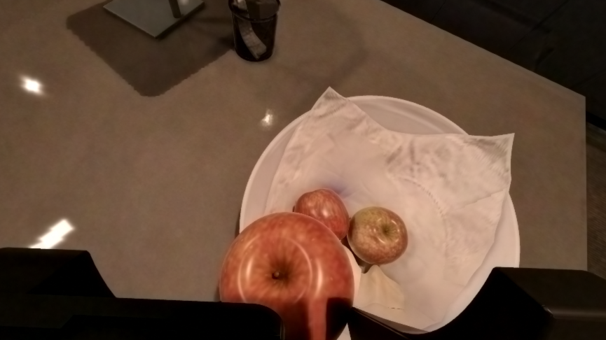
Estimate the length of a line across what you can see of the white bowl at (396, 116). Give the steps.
Real size ≈ 13.8 cm
Edges: (355, 104), (465, 132)
Apparent size = sqrt((465 - 355)^2 + (132 - 104)^2) = 114 px
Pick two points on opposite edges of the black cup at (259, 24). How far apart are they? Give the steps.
Real size ≈ 8.6 cm
Edges: (232, 24), (276, 24)
Apparent size = 276 - 232 = 44 px
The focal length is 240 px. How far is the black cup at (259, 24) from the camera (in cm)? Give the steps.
Distance = focal length * real size / apparent size = 240 * 8.6 / 44 = 46.9 cm
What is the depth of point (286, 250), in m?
0.138
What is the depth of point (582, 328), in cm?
3.8
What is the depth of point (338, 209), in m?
0.315
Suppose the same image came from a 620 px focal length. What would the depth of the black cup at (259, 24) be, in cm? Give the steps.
Distance = focal length * real size / apparent size = 620 * 8.6 / 44 = 121.2 cm
